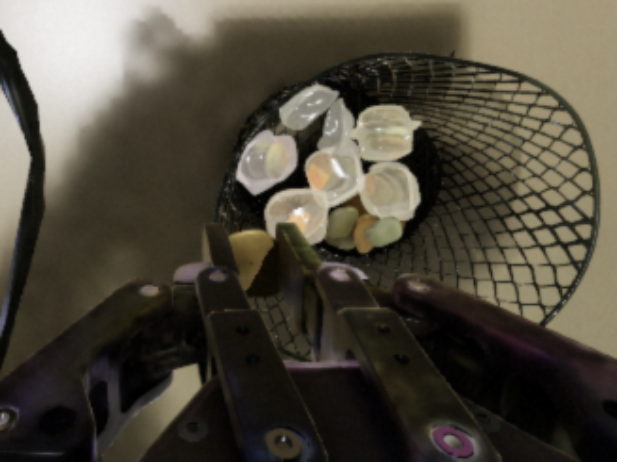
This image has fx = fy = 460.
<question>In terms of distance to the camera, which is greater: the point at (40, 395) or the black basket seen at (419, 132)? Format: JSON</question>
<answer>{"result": "black basket seen at (419, 132)"}</answer>
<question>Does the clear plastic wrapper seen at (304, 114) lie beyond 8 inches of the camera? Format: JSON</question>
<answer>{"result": true}</answer>
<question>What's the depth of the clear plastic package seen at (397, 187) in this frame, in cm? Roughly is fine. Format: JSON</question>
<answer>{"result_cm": 33}</answer>
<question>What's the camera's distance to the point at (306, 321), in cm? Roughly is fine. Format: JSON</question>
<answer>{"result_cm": 15}</answer>
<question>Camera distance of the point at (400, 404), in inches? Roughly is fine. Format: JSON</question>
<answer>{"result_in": 4}</answer>
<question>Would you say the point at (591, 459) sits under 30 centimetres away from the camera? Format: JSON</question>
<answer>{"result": true}</answer>
